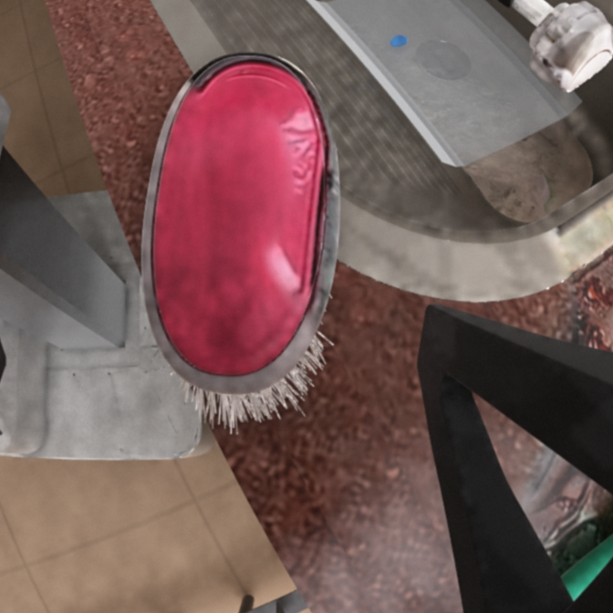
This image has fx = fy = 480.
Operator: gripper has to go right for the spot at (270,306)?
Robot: yep
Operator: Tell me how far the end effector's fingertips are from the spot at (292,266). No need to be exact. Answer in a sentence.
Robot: From the fingertips, the distance to the spot at (292,266) comes to 6 centimeters.
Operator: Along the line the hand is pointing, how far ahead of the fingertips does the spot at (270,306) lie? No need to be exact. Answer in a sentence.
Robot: Ignoring sideways offset, the spot at (270,306) is ahead of the fingertips along the tool axis by 5 centimeters.
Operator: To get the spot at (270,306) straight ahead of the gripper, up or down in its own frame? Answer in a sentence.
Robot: To aim directly at the spot at (270,306), the end effector must shift, in its own frame, down.
